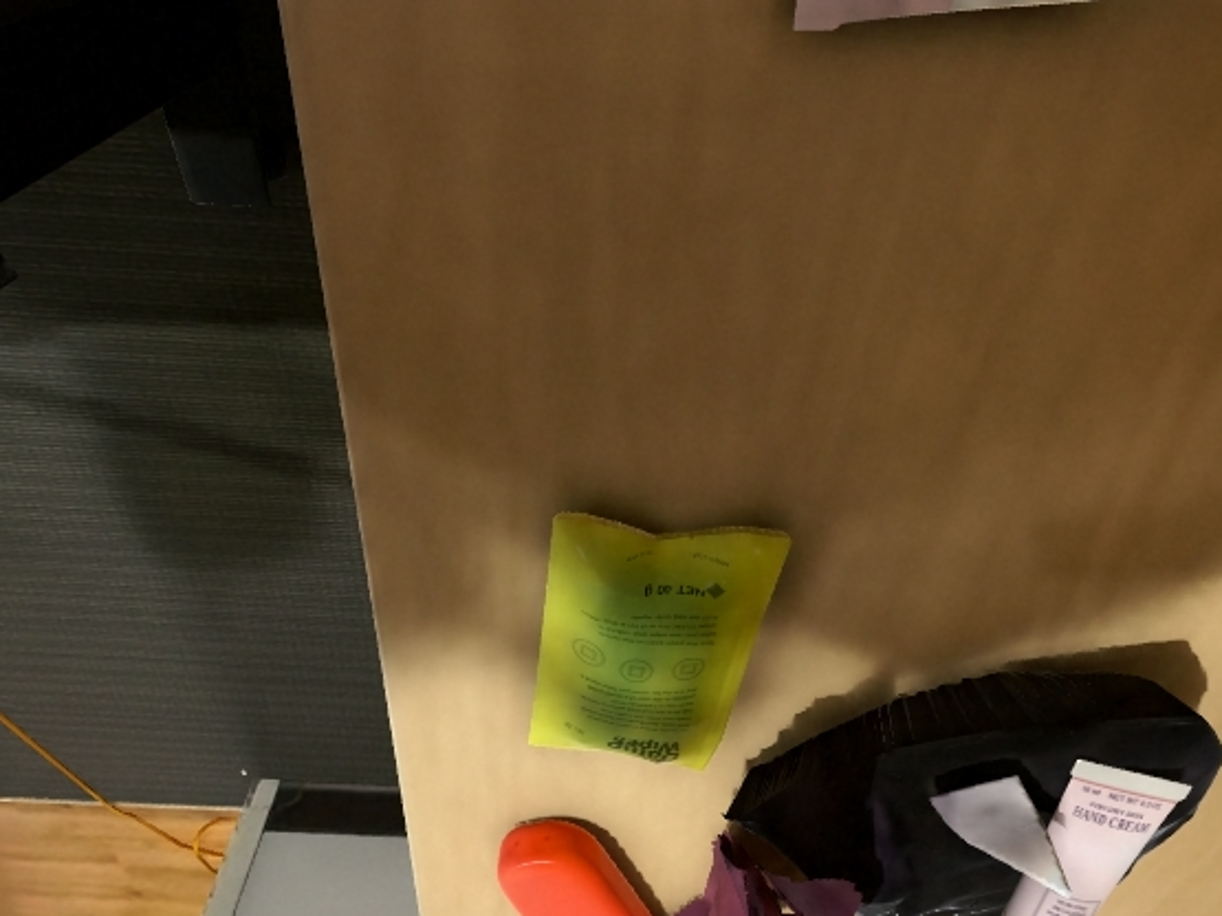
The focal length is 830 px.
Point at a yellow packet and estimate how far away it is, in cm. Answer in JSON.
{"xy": [646, 688], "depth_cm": 23.4}
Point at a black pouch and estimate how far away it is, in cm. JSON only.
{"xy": [976, 822], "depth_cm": 23.1}
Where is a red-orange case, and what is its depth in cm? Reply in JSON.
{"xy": [580, 897], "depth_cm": 30.8}
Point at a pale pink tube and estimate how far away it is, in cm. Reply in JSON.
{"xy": [1079, 824], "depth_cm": 23.0}
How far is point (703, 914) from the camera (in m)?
0.35
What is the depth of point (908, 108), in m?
0.16
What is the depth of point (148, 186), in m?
0.91
